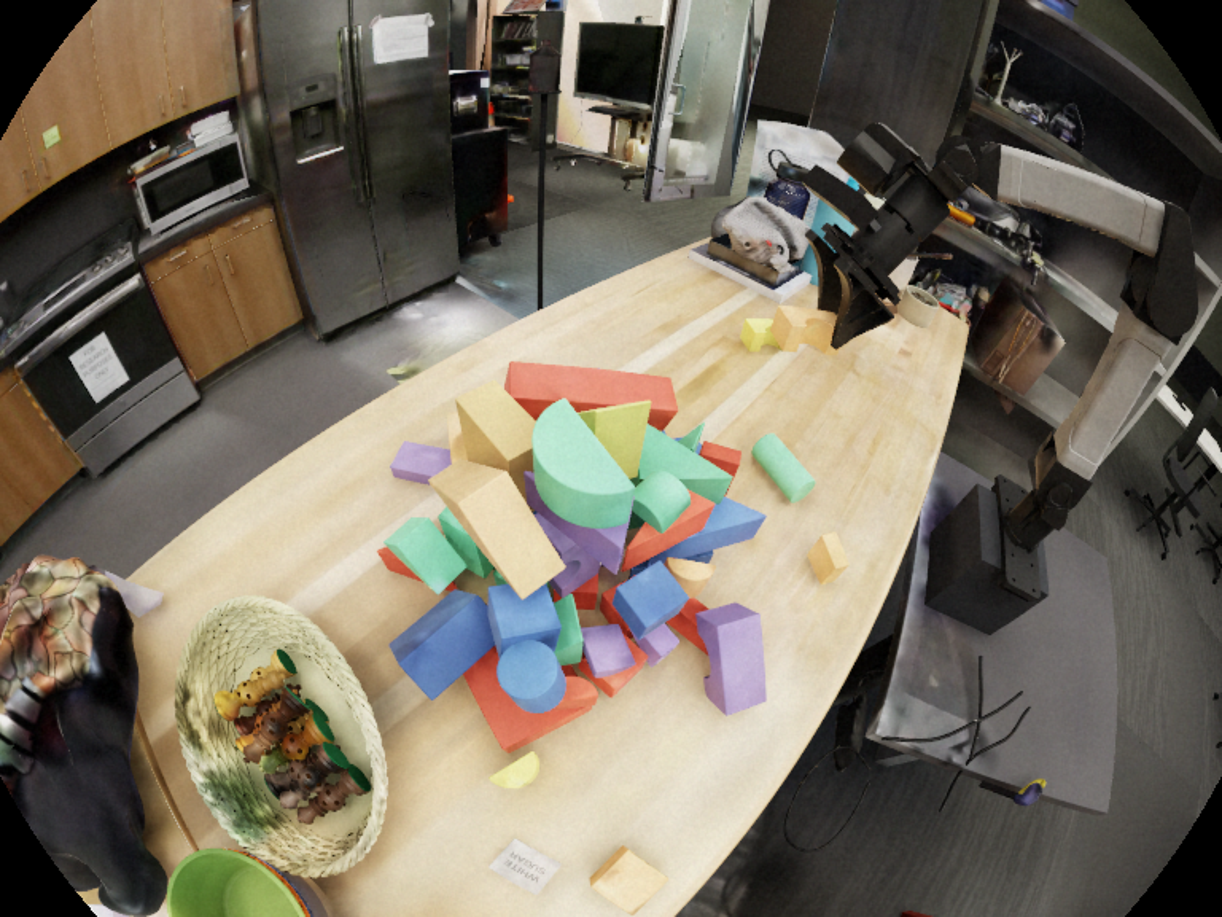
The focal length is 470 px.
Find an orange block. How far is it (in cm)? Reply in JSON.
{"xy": [788, 317], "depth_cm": 46.4}
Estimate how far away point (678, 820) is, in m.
0.282
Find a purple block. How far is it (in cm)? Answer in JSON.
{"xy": [735, 624], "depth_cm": 31.5}
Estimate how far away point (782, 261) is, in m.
0.734
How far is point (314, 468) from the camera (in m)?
0.459
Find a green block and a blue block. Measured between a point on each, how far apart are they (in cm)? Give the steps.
Green block: pixel (562, 460), depth ≈ 26.0 cm
Blue block: pixel (521, 663), depth ≈ 26.1 cm
Offset across the image ≈ 12.3 cm
Depth offset = 26.1 − 26.0 = 0.1 cm
Straight-line distance = √(offset across the image² + depth offset²) = √(12.3² + 0.1²) = 12.3 cm
